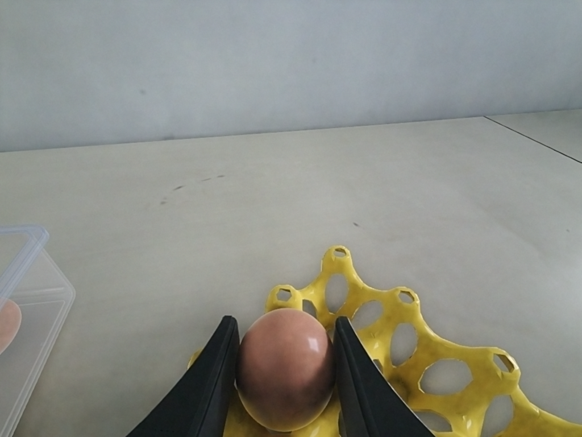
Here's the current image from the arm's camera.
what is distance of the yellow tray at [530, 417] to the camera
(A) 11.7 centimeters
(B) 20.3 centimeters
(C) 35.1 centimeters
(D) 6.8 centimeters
A
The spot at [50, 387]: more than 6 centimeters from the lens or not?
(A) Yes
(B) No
A
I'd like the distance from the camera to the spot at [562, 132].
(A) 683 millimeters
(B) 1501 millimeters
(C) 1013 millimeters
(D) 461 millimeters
D
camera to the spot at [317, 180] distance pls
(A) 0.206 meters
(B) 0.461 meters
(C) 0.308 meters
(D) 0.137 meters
C
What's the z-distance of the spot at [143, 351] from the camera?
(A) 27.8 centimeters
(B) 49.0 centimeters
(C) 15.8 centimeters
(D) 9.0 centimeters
C
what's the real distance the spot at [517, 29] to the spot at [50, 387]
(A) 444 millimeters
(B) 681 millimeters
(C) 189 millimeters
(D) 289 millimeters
B
